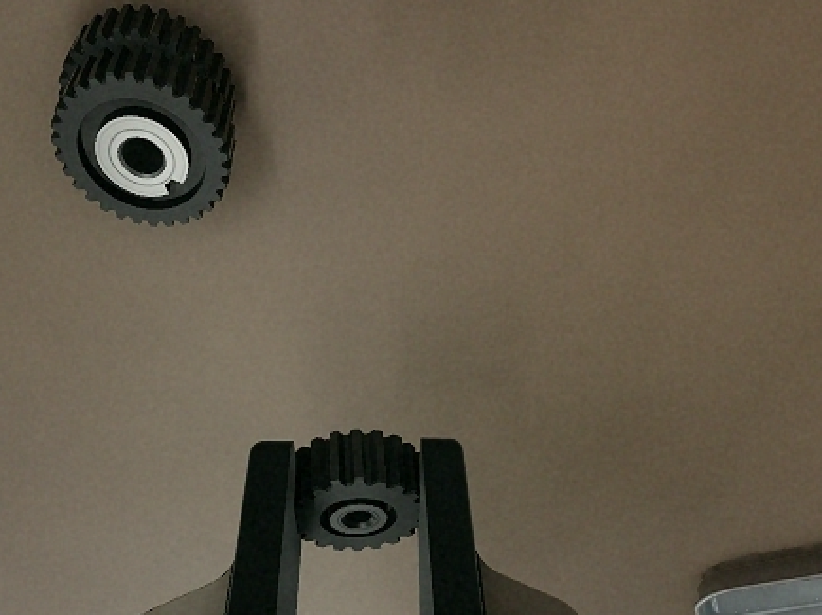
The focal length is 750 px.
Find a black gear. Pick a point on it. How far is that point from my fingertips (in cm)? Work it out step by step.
Where the fingertips would meet: at (359, 479), depth ~ 12.1 cm
Black gear: at (127, 99), depth ~ 13.5 cm
Ahead = object depth - fingertip depth = 13.5 - 12.1 = 1.4 cm
Right of the fingertips ~ -4.2 cm
Down from the fingertips ~ -6.7 cm
Straight-line distance = sqrt(ahead**2 + right**2 + down**2) = sqrt(1.4**2 + (-4.2)**2 + (-6.7)**2) = 8.0 cm
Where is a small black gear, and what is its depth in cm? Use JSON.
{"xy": [343, 470], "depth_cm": 11.2}
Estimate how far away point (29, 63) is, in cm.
14.9
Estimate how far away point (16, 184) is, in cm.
17.0
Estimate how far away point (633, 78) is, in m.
0.152
